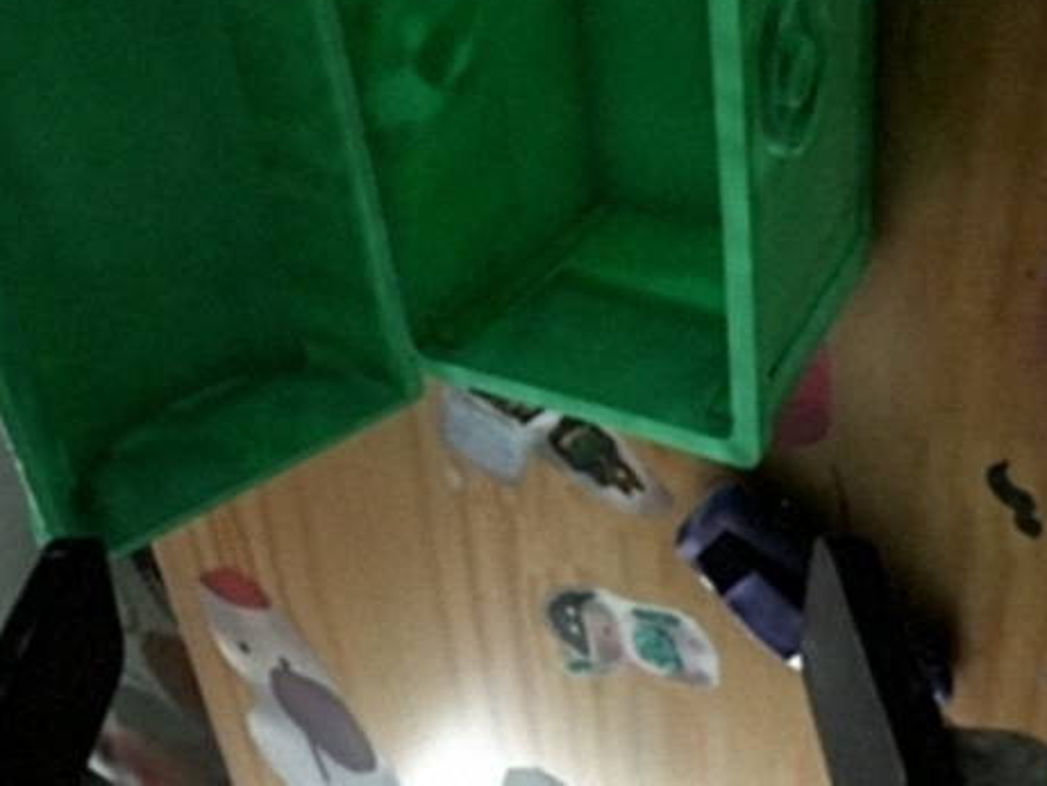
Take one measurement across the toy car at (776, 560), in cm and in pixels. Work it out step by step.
Real size ~ 2.8 cm
Edge pixels: (725, 606), (806, 534)
Apparent size = sqrt((806 - 725)**2 + (606 - 534)**2) = 108 px
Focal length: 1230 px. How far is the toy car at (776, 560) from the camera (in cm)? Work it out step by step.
Distance = focal length * real size / apparent size = 1230 * 2.8 / 108 = 31.9 cm
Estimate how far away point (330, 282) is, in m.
0.24
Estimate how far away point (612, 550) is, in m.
0.36
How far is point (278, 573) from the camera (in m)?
0.47
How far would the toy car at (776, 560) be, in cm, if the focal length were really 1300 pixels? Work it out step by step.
Distance = focal length * real size / apparent size = 1300 * 2.8 / 108 = 33.7 cm
